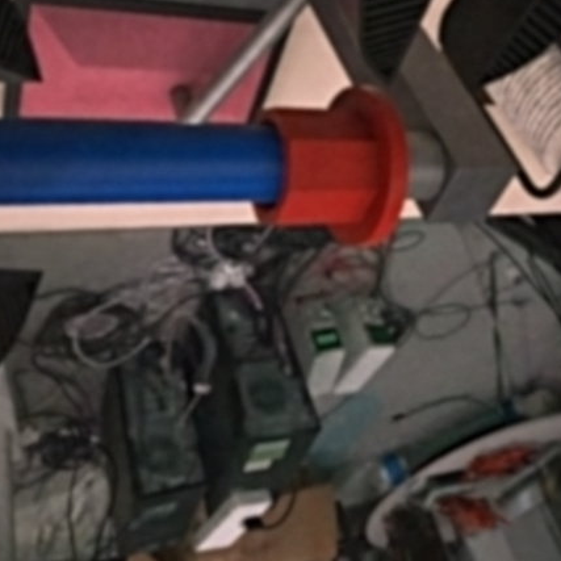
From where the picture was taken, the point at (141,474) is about 1.6 m away.
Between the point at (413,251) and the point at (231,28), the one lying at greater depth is the point at (413,251).
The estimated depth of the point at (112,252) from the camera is 1.5 m.
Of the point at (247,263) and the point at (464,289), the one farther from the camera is the point at (464,289).
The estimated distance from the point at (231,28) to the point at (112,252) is 1.2 m.
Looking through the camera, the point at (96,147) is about 0.2 m away.
